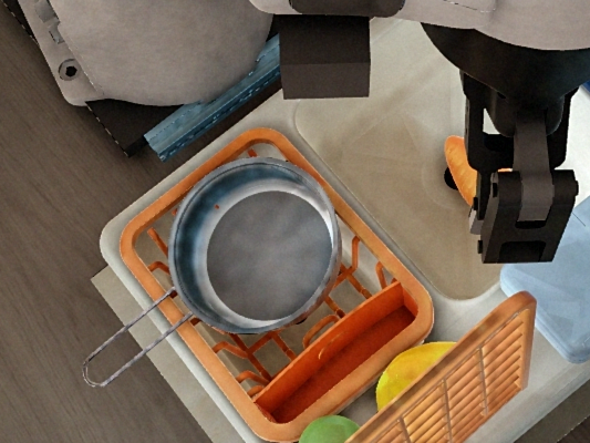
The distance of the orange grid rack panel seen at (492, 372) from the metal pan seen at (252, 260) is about 7.4in.
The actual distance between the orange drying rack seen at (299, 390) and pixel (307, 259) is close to 2.9in.
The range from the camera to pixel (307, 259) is 28.5in.
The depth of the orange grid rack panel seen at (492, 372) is 23.4in.
